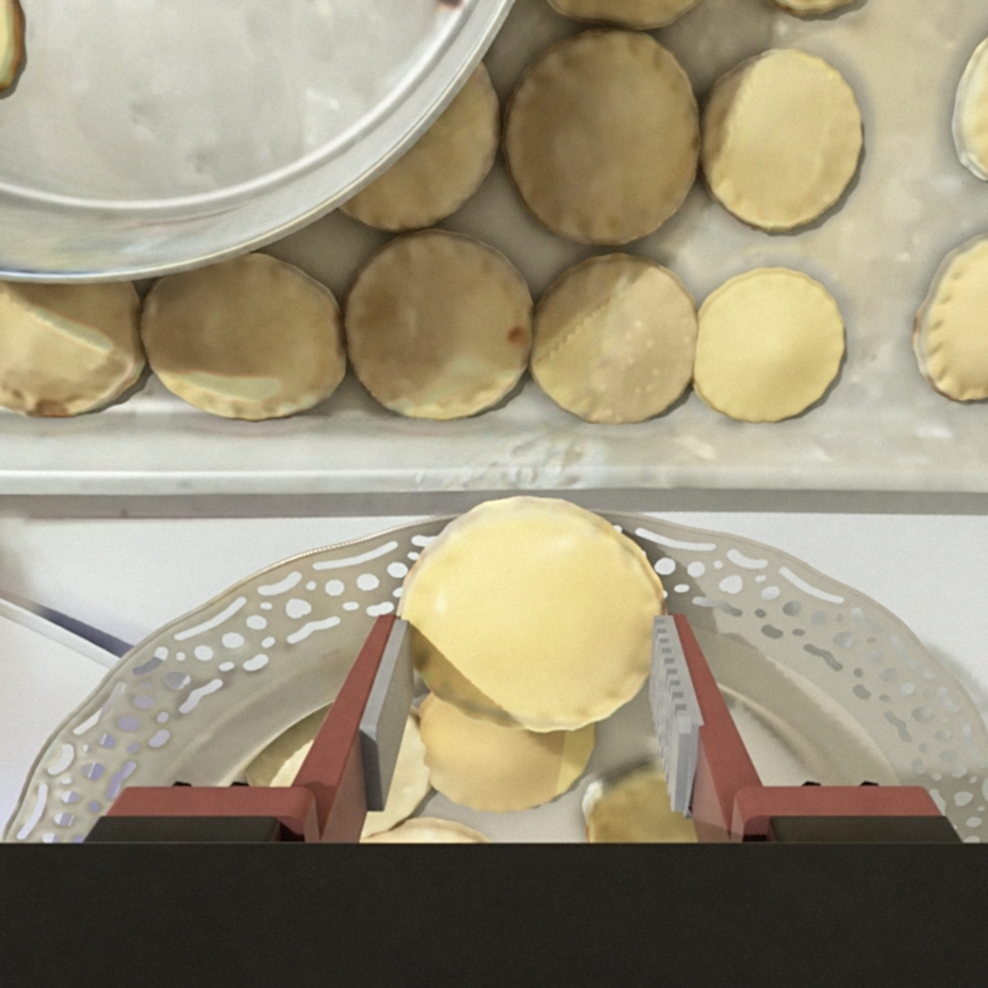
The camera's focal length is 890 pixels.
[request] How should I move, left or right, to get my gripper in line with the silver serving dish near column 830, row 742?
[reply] right
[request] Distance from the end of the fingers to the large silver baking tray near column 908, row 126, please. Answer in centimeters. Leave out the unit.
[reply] 20.0
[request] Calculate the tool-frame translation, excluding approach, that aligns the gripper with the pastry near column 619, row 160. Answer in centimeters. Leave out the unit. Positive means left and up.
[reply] [-2.4, 9.9]
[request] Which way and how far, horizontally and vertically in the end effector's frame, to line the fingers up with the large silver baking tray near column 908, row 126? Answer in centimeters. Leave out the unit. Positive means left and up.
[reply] [-11.1, 10.9]
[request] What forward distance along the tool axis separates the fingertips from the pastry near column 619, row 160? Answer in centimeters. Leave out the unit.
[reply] 10.6
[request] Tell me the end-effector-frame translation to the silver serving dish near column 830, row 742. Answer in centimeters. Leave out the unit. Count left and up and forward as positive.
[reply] [-8.0, -4.6, 3.3]
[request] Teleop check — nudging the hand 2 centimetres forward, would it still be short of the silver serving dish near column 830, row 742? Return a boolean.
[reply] True
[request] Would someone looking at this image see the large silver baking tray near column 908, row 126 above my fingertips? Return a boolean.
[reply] True
